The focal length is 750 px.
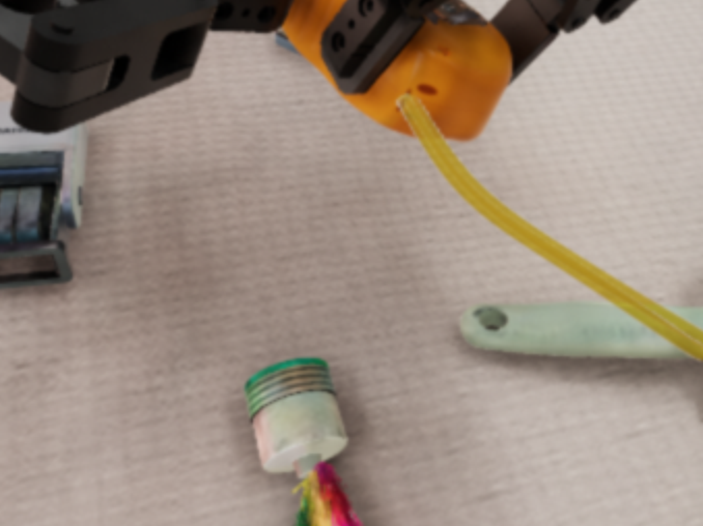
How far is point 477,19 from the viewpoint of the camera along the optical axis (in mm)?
259

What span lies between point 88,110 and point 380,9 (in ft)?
0.280

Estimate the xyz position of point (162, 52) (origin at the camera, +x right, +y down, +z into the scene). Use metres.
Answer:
(-0.051, -0.058, 0.204)

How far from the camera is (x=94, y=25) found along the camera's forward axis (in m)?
0.166

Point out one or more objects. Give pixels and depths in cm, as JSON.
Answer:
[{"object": "grey roller stamp", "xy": [30, 212], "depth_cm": 37.4}, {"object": "orange tape measure", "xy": [432, 85], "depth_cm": 22.8}, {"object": "colourful tufted cylinder", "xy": [301, 392], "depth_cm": 31.9}]

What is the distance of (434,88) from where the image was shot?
0.750 feet

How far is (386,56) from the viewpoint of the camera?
22.5 centimetres

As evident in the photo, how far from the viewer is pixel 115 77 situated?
0.183 m

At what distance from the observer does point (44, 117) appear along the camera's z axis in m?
0.168

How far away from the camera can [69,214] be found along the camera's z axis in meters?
0.379

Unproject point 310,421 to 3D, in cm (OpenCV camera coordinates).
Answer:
(-1.6, 6.2, 31.2)

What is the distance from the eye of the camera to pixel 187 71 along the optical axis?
0.208 metres
